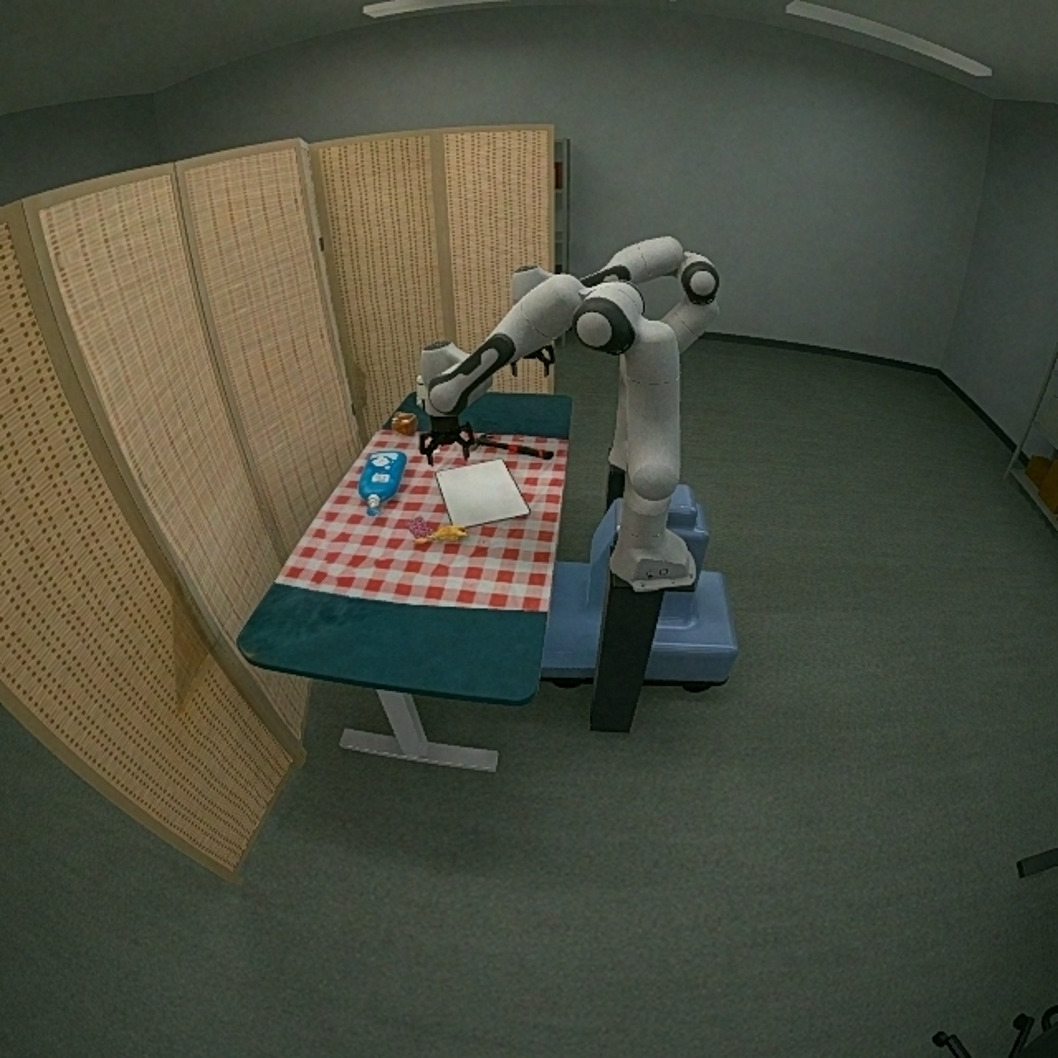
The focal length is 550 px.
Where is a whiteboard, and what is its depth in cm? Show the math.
Pixel: (473, 496)
Opposite edges: (443, 501), (517, 486)
Span in the image = sqrt((517 - 443)**2 + (501 - 486)**2) = 76 px
Real span ~ 22.9 cm
Depth = focal length * real span / span in the image = 550 * 22.9 / 76 = 165.7 cm
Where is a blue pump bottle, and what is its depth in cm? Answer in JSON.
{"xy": [392, 463], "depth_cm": 165.7}
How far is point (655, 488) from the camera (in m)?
1.070
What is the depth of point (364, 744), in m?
1.740
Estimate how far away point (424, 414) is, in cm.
203.6
